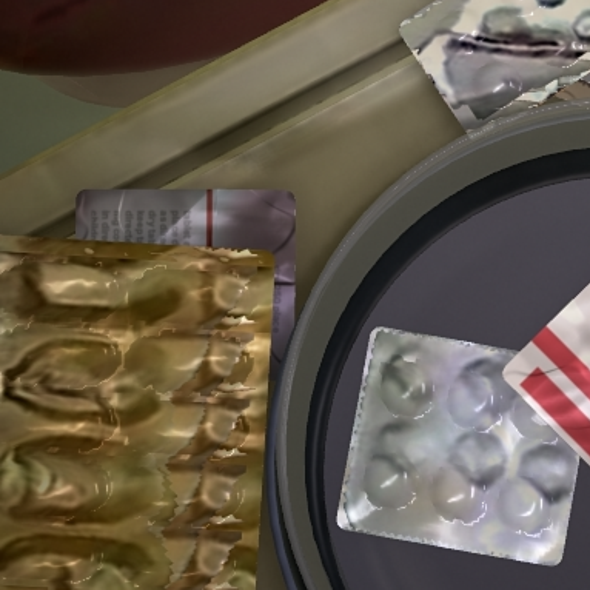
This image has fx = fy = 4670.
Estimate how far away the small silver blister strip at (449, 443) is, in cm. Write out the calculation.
Real size ≈ 6.4 cm
Opposite edges: (354, 426), (577, 466)
Apparent size = sqrt((577 - 354)^2 + (466 - 426)^2) = 227 px
Distance = focal length * real size / apparent size = 4670 * 6.4 / 227 = 131.7 cm
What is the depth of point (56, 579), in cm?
130.2
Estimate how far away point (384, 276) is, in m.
1.32
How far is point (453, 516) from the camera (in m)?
1.30
